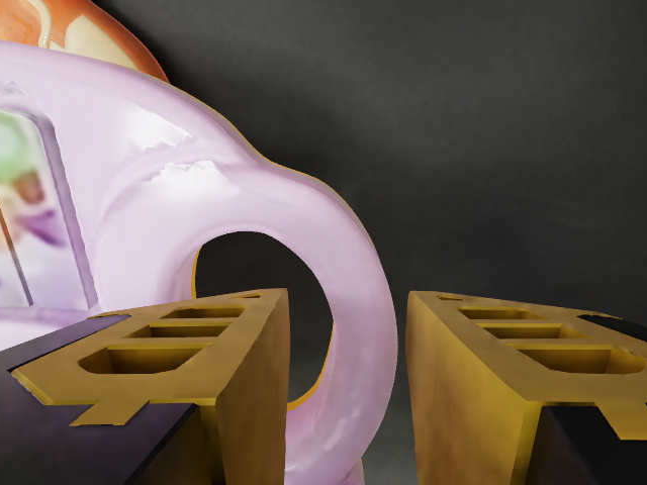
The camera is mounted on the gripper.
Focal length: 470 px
what depth is the point at (490, 182) at
Give it in inches. Round it. Tell me briefly.
Answer:
7 inches.
Which of the two, the point at (521, 228) or the point at (164, 21), is further from the camera? Answer in a sentence.
Answer:
The farther one is the point at (521, 228).
Can you tell how far the point at (441, 262) is from the camera? Give it in inches. Round it. Tell me briefly.
Answer:
Roughly 8 inches from the viewpoint.
Which is more close to camera, the point at (126, 319) or the point at (148, 220)? Answer in a sentence.
Answer:
The point at (126, 319) sits closer.
How far is the point at (471, 157) from me, looking through this camera? Give it in inches. Round it. Answer in a sentence.
Answer:
I'd say 7 inches.
Find the real distance, not the image one, between the point at (471, 157) and the point at (441, 262). Give it in inches. Round it. Tell me briefly.
Answer:
roughly 2 inches
